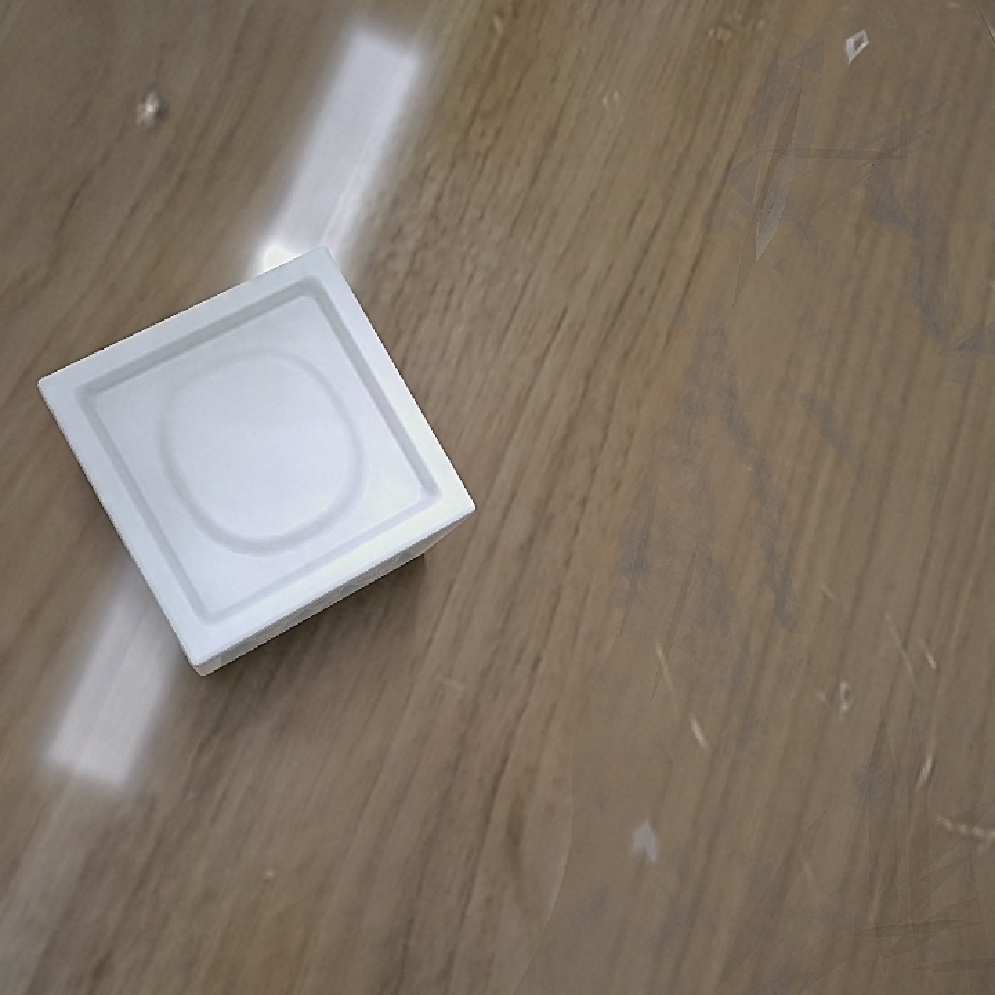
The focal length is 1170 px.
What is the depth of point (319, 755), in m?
0.236
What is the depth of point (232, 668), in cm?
23.6
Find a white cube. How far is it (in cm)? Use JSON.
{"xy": [266, 517], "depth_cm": 19.0}
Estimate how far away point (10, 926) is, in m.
0.220
